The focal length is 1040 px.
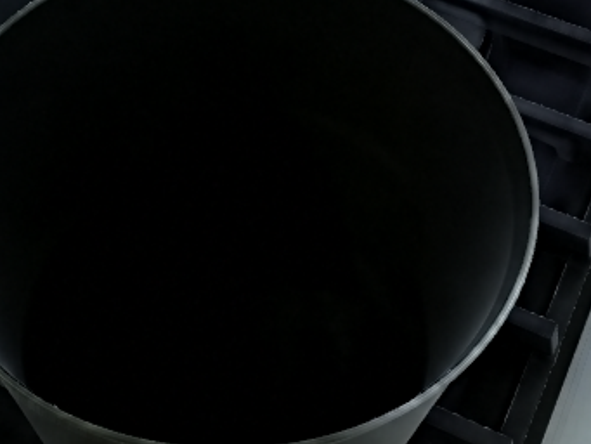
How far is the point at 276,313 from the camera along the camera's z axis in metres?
0.44

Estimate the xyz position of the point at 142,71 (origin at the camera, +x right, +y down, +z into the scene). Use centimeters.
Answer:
(-5.9, -5.8, 40.6)

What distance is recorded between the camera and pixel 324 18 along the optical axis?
0.39 m

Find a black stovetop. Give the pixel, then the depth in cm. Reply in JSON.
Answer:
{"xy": [562, 134], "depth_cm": 51.7}

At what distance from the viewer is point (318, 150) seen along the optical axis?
0.44 meters

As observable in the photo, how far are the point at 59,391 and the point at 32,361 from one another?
0.054ft

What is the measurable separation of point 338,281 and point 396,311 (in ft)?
0.10

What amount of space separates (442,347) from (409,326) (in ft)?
0.14

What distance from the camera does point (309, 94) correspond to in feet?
1.38

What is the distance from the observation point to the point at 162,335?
433 mm

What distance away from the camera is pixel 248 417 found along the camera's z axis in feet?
1.36

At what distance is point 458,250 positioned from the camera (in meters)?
0.39

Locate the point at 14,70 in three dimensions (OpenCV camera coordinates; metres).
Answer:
(-0.097, -0.052, 0.359)

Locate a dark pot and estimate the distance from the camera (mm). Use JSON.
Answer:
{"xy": [188, 254], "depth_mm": 455}

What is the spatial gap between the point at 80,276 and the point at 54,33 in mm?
116

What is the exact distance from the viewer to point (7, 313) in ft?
1.27
